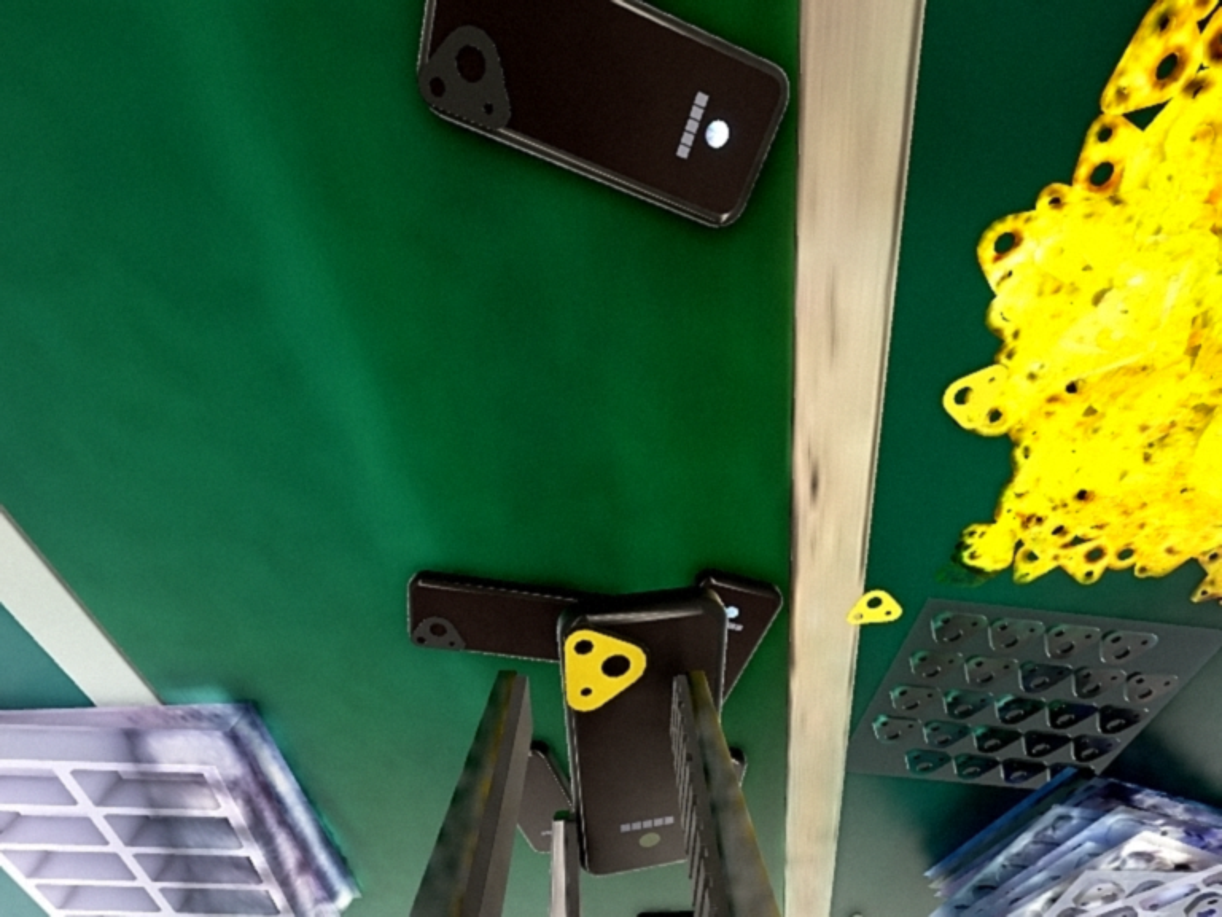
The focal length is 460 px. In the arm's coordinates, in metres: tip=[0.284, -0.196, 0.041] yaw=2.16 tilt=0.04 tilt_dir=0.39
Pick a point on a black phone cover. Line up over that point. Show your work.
Black phone cover: at (594, 59)
Going straight down, the gripper lands at: (601, 681)
Gap right in the picture ≈ -0.003 m
Gap up in the picture ≈ 0.158 m
Picture right, in the arm's axes = (cos(yaw), sin(yaw)) = (cos(2.16), sin(2.16)) = (-0.556, 0.831)
Picture up, in the arm's axes = (-sin(yaw), cos(yaw)) = (-0.831, -0.556)
Move = gap right × picture right + gap up × picture up = -0.003 × (-0.556, 0.831) + 0.158 × (-0.831, -0.556) = (-0.130, -0.090) m
New position = tip + move = (0.284, -0.196) + (-0.130, -0.090) = (0.154, -0.286) m
Distance to move = √((-0.130)² + (-0.090)²) = 0.158 m
Lined up before the move (within 0.02 m)? 0.158 ≥ 0.02, so no
